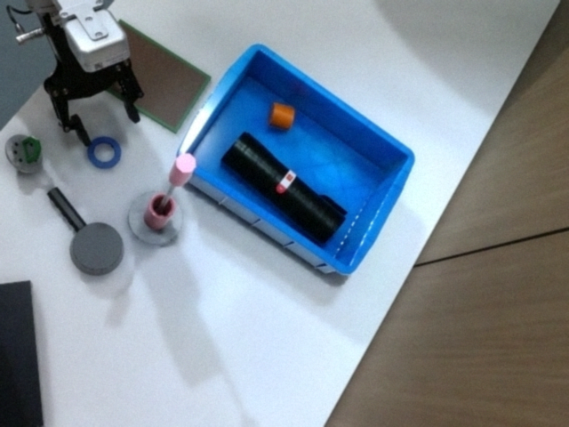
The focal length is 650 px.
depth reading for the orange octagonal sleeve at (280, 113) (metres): 0.804
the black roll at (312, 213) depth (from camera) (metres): 0.775
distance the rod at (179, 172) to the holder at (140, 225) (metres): 0.235
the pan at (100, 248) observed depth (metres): 0.716
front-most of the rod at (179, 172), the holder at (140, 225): rod
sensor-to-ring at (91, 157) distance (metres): 0.752
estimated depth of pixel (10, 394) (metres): 0.658
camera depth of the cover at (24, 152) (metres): 0.721
